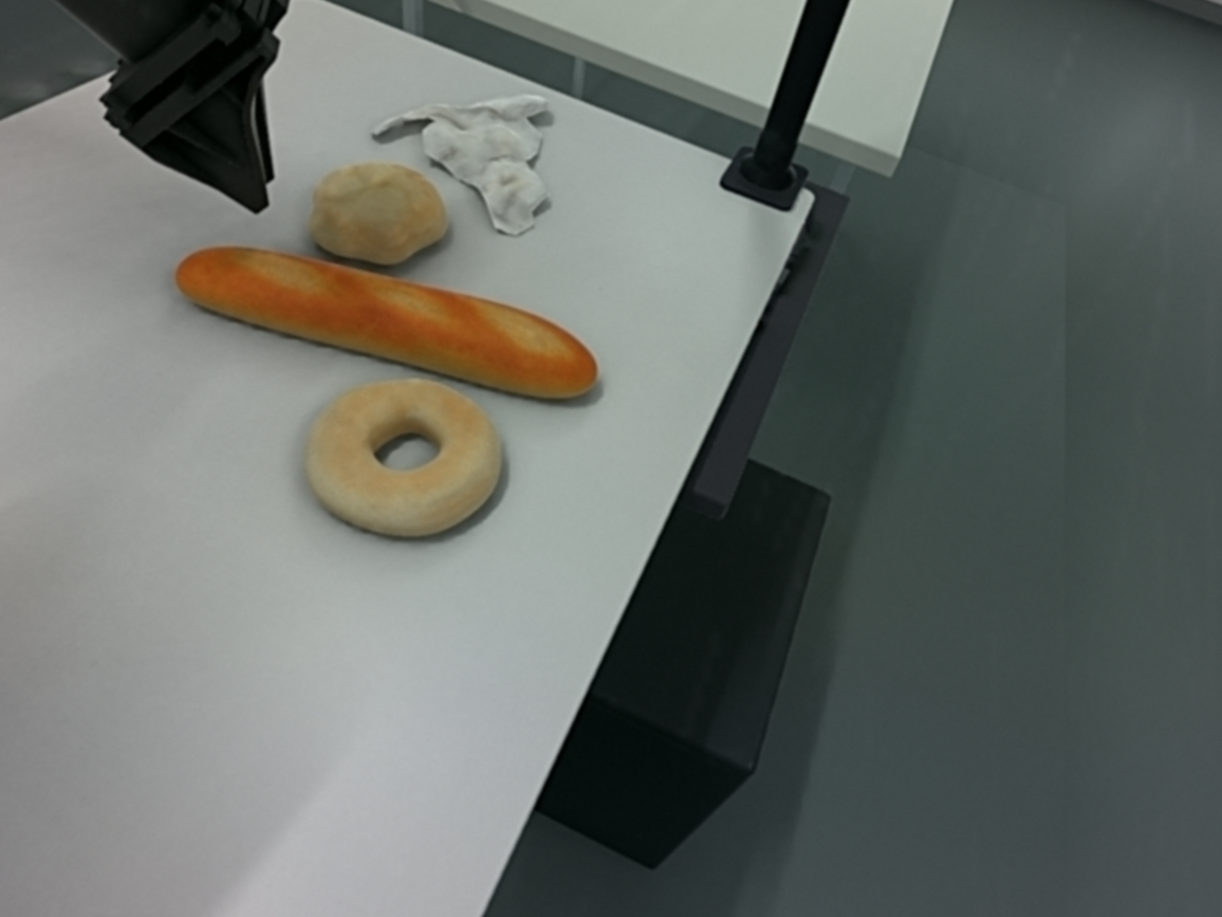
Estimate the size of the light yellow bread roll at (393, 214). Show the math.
True span: about 9.8 cm
Edges: (313, 198), (447, 225)
Apparent span = sqrt((447 - 313)^2 + (225 - 198)^2) = 137 px
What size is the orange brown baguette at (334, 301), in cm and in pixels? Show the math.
True span: about 27.9 cm
Edges: (180, 261), (598, 371)
Apparent span = sqrt((598 - 180)^2 + (371 - 261)^2) = 432 px
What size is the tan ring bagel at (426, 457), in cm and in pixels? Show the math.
True span: about 10.8 cm
Edges: (304, 457), (500, 457)
Apparent span = 500 - 304 = 196 px
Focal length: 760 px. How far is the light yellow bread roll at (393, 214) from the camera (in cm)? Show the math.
Depth = focal length * true span / apparent span = 760 * 9.8 / 137 = 54.4 cm
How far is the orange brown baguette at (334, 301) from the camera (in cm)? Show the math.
Depth = focal length * true span / apparent span = 760 * 27.9 / 432 = 49.1 cm
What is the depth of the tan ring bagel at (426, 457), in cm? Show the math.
Depth = focal length * true span / apparent span = 760 * 10.8 / 196 = 41.9 cm
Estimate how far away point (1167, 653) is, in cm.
140.2
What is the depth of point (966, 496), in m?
1.556
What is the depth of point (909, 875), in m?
1.069
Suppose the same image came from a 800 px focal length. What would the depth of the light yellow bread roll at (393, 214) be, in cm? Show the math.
Depth = focal length * true span / apparent span = 800 * 9.8 / 137 = 57.2 cm
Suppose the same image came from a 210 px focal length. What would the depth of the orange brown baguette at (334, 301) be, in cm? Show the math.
Depth = focal length * true span / apparent span = 210 * 27.9 / 432 = 13.6 cm
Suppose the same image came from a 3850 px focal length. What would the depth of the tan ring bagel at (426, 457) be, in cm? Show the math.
Depth = focal length * true span / apparent span = 3850 * 10.8 / 196 = 212.1 cm
